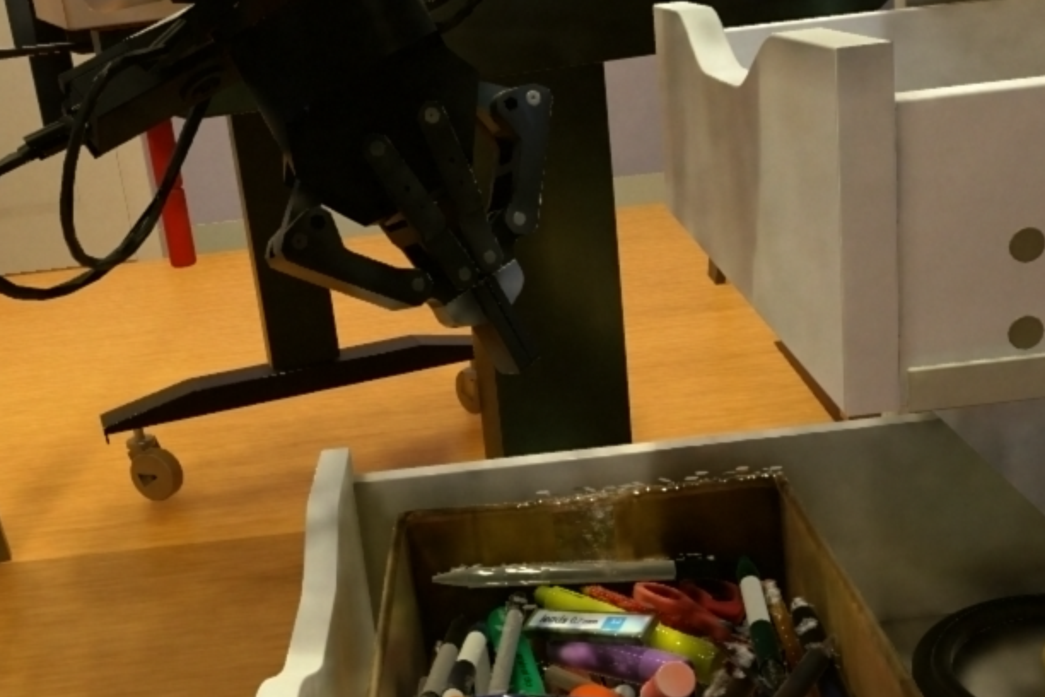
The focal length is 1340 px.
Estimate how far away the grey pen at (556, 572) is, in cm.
68.2
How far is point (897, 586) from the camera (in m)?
0.732
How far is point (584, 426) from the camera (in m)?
0.987
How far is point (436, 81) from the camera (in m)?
0.505
